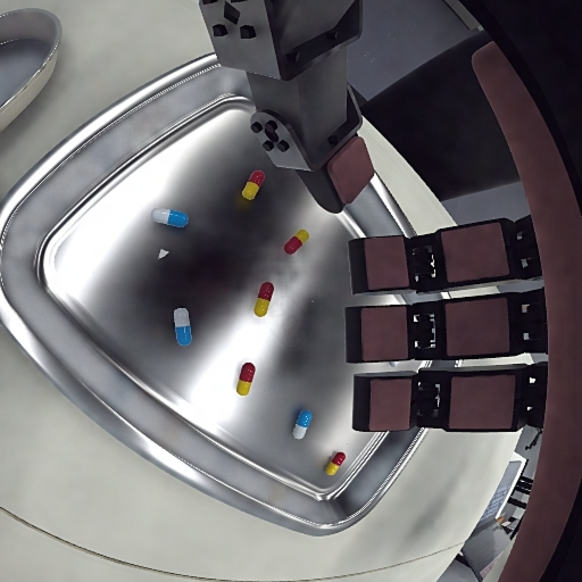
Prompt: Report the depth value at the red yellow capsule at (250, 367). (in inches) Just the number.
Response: 5.7

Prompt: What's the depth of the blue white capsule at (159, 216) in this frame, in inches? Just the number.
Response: 4.9

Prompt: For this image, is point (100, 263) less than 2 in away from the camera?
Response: No.

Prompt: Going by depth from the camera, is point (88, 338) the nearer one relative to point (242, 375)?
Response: Yes.

